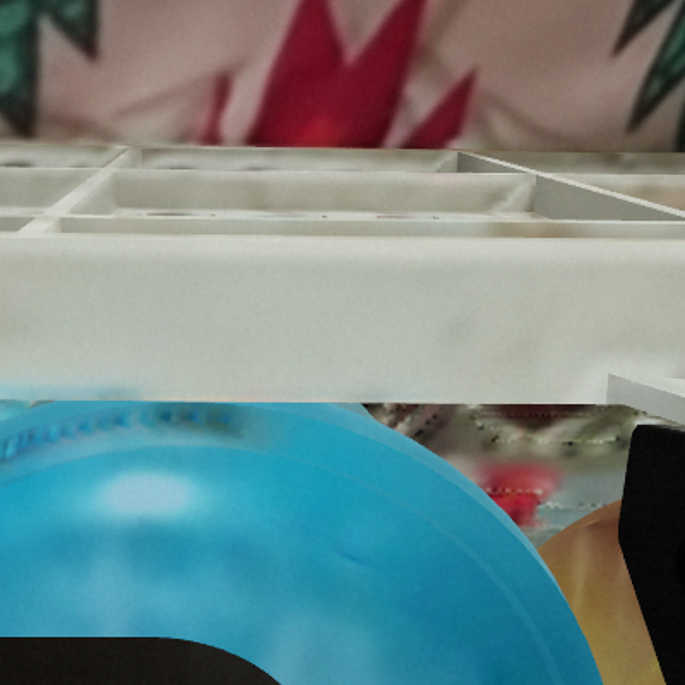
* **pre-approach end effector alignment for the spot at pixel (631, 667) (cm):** right 6.0, down 4.5
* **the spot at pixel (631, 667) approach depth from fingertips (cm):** 2.6
